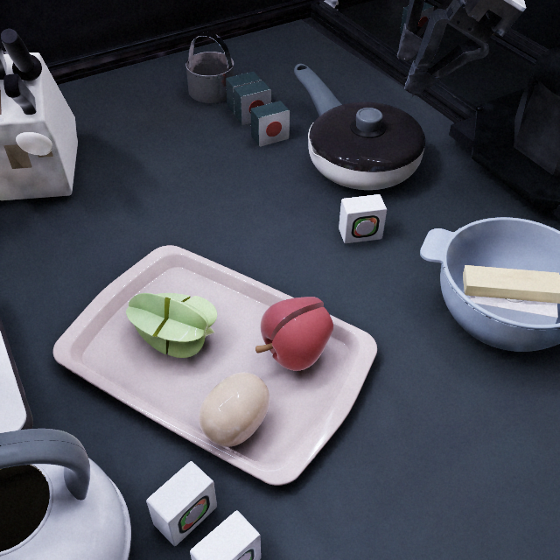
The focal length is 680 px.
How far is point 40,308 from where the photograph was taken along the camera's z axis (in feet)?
1.830

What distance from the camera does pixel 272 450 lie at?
0.467 metres

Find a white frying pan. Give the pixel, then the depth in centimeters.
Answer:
(395,176), 64.4 centimeters

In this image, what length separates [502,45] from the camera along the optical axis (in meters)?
0.870

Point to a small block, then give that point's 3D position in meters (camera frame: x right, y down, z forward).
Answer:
(275, 126), at (-0.005, -0.161, 0.708)

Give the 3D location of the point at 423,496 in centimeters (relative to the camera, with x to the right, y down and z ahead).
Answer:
(9.5, 14.4, 44.8)

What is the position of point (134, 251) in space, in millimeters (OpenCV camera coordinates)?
(-131, -25, 606)

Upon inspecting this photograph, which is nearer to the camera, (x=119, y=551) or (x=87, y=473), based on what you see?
(x=87, y=473)

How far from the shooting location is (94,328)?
535mm

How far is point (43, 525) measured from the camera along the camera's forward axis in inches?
14.22

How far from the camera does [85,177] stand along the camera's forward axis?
67.9 centimetres

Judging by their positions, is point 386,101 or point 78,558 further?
point 386,101

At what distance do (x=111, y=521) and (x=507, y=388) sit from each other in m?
0.299

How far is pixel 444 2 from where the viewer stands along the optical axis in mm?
628

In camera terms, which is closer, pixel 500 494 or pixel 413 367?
pixel 500 494

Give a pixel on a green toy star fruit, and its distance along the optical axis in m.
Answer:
(181, 330), 0.500 m

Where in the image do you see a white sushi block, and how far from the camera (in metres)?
[178, 513], 0.400 metres

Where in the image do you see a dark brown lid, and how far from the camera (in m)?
[396,140], 0.651 m

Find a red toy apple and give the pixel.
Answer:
(292, 333)

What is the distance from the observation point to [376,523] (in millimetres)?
435

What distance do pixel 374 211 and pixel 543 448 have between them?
0.780ft

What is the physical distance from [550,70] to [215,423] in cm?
45.7

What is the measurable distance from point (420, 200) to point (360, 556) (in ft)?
1.170
